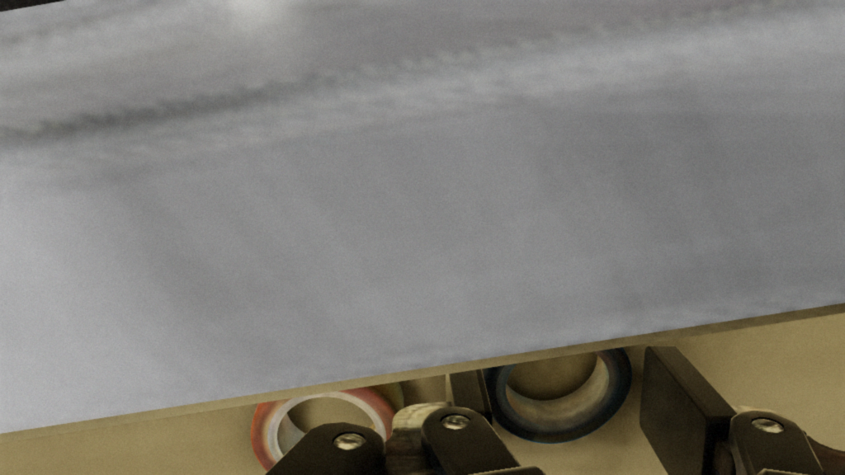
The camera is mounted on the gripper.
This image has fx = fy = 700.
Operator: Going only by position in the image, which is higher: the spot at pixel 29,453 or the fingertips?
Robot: the fingertips
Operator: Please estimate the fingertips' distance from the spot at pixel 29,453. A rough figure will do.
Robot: 0.14 metres
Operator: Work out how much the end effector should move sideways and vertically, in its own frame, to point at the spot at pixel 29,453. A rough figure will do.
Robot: 0.14 metres left, then 0.03 metres down
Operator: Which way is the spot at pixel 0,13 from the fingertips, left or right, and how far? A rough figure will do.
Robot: 0.13 metres left
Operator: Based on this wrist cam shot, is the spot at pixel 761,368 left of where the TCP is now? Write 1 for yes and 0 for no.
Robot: 0
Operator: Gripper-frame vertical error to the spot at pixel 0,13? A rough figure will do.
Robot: 0.09 metres up
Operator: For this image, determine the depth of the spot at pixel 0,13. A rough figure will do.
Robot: 0.16 metres
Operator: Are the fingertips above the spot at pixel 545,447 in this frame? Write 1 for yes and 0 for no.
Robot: 1
